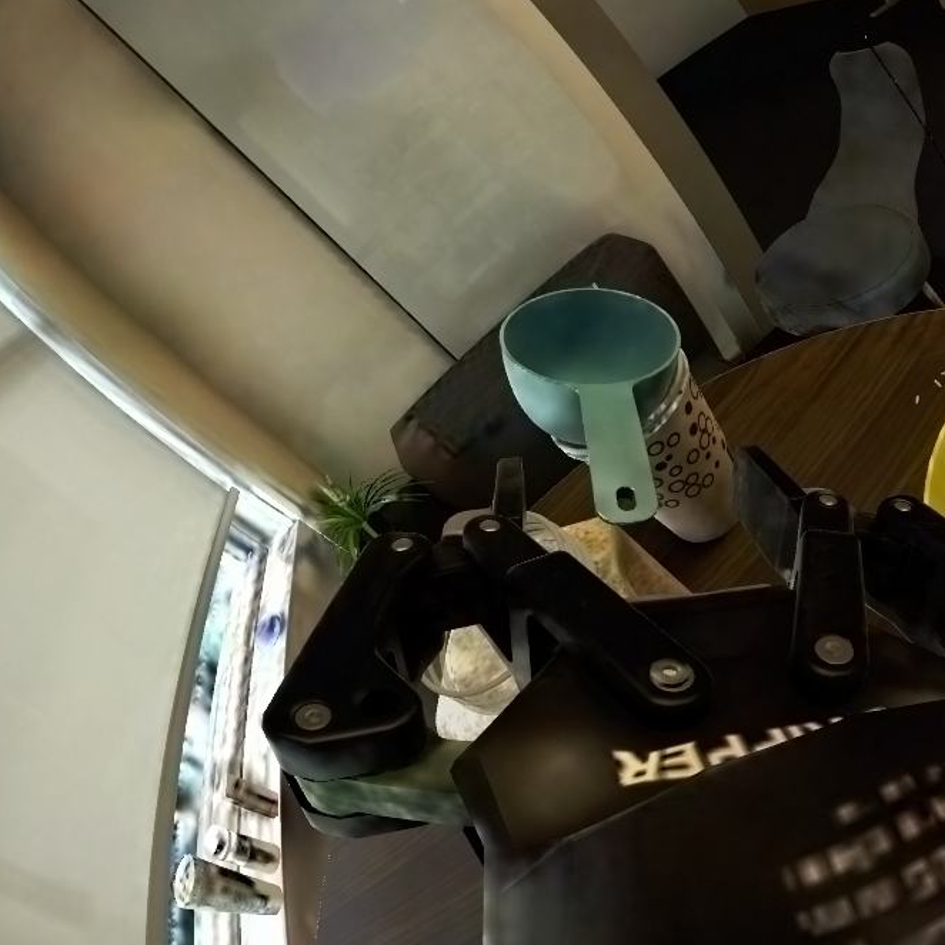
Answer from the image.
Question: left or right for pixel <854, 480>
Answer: Easy: right.

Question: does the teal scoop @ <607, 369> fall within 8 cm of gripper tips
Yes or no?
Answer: No

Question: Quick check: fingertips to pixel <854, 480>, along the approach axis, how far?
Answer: 0.114 m along the approach axis.

